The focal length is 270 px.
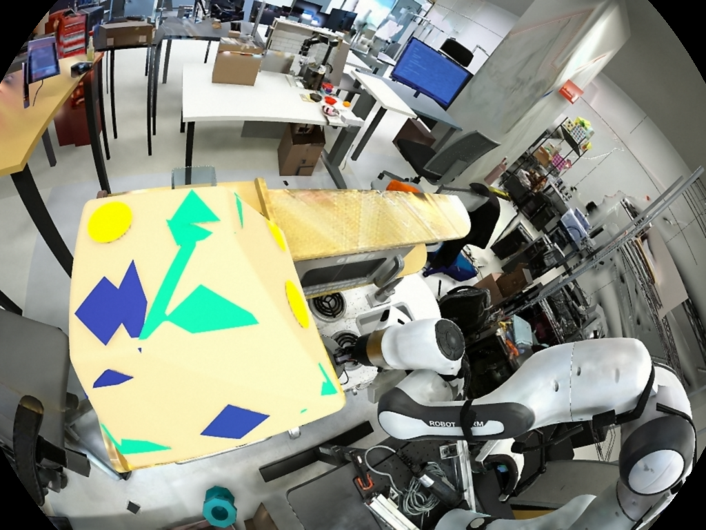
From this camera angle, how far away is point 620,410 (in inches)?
6.89

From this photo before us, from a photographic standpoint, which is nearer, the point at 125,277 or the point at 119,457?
the point at 125,277

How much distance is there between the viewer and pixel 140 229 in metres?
0.135

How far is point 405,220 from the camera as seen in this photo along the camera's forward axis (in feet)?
1.981

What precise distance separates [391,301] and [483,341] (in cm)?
84.8

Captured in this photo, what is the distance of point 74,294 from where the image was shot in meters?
0.096

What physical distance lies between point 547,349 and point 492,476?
0.697m

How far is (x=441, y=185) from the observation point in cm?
123.7

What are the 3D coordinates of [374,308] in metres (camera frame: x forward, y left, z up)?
(0.969, -0.075, -0.154)

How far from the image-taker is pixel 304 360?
18.3cm

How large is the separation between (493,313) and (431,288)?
20.21 inches

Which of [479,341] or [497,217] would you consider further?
[479,341]

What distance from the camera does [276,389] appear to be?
0.523 feet

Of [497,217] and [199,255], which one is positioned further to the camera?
[497,217]

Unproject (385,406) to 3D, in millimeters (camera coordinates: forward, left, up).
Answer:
(385, -51, -220)

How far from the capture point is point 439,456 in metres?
0.600

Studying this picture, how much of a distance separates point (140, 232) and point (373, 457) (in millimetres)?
666
